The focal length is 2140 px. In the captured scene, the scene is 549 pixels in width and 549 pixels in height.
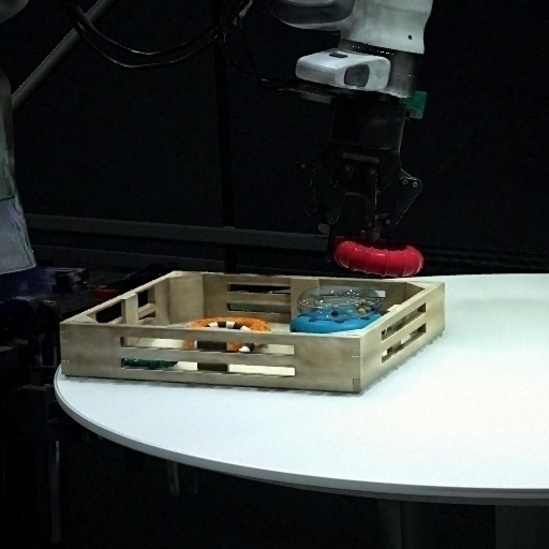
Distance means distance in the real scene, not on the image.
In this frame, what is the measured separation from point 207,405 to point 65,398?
0.138 metres

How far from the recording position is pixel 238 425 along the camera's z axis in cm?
184.6

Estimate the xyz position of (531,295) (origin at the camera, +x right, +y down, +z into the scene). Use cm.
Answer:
(28.6, 2.3, 239.0)

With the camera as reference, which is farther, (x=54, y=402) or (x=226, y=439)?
(x=54, y=402)

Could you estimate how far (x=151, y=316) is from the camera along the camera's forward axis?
223.2cm

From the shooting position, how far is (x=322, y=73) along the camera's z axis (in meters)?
2.174

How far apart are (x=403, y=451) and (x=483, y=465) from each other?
7.7cm

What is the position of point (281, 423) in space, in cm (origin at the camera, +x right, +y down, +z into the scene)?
(0.6, 12.8, 185.0)

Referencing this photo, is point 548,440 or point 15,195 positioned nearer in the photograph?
point 548,440

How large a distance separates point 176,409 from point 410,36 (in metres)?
0.523

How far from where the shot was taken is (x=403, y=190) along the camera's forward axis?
2.242 meters

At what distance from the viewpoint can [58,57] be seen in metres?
3.064

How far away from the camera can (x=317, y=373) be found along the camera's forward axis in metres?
1.952

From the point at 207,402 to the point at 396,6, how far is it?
503mm

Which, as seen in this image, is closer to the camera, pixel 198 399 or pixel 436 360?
pixel 198 399

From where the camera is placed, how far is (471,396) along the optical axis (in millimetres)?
1928

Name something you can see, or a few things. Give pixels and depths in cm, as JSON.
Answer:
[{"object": "red ring", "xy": [392, 253], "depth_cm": 222.8}, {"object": "clear ring", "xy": [358, 308], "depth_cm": 211.7}, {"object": "wooden tray", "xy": [300, 360], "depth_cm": 195.6}]

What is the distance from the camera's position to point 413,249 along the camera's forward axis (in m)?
2.262
